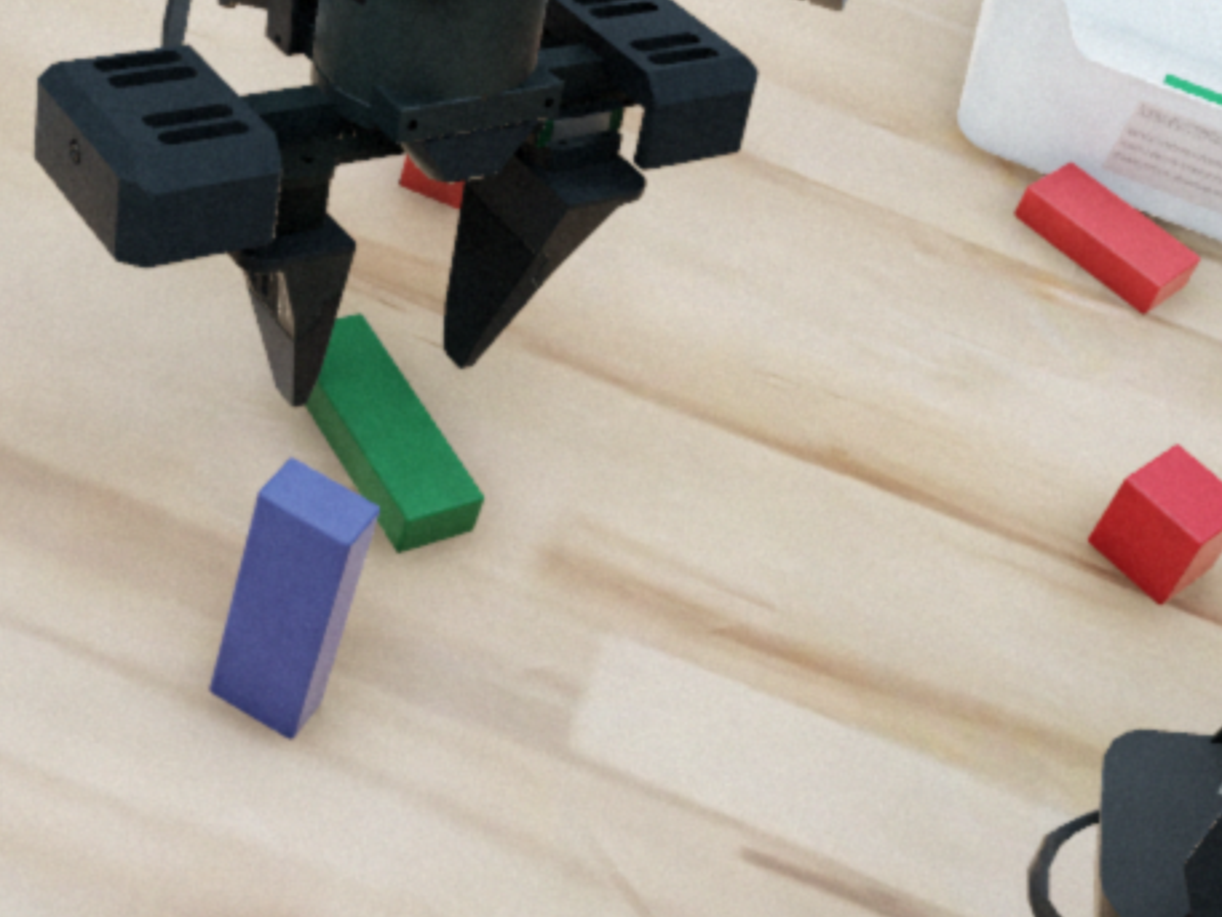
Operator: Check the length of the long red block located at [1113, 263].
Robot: 6.4 centimeters
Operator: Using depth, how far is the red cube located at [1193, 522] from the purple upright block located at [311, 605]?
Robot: 27.9 centimeters
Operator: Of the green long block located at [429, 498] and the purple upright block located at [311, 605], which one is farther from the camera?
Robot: the green long block
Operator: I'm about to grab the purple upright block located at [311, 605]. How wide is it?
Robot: 2.8 centimeters
